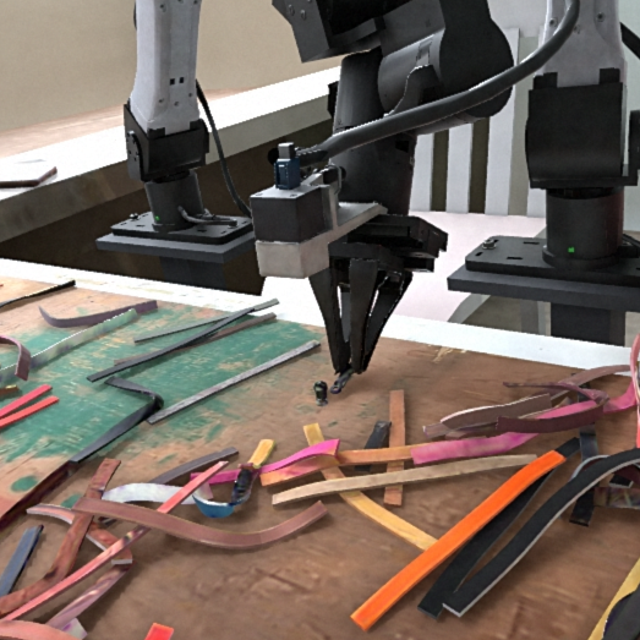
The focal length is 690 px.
[request] Nearer to camera: the bent charcoal strip near 158,401, or the dark grey strip near 603,496?
a: the bent charcoal strip
b: the dark grey strip
[reply] b
[request] What distance separates the spot at pixel 296,399 from the camera?
a: 0.457 m
b: 0.231 m
[reply] a
[request] What's the 3D distance the dark grey strip near 603,496 to the bent charcoal strip near 158,401?
a: 0.065 m
b: 0.288 m
c: 0.137 m
[reply] b
